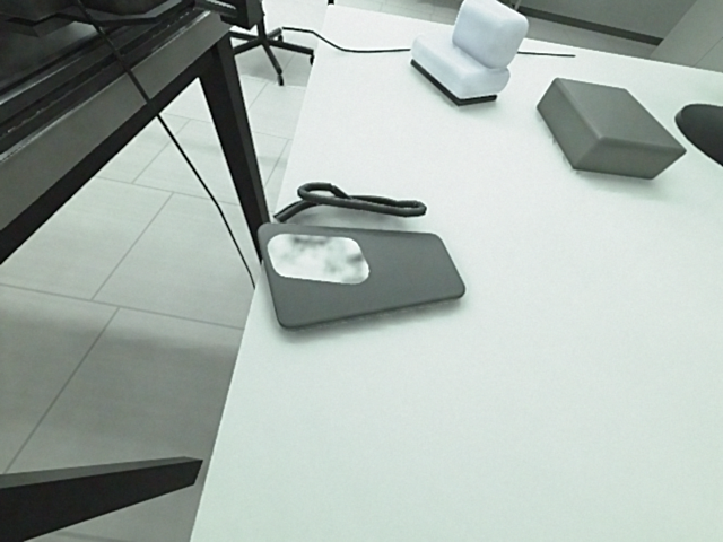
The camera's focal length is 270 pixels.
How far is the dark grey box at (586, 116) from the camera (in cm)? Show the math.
Actual size ≈ 14.5 cm
Edges: (551, 81), (650, 179)
Size in the image = √((650 - 551)² + (179 - 81)²) = 139 px
Depth = focal length × actual size / size in the image = 270 × 14.5 / 139 = 28.2 cm
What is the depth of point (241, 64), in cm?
173.5
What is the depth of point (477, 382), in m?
0.15
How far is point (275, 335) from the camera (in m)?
0.15
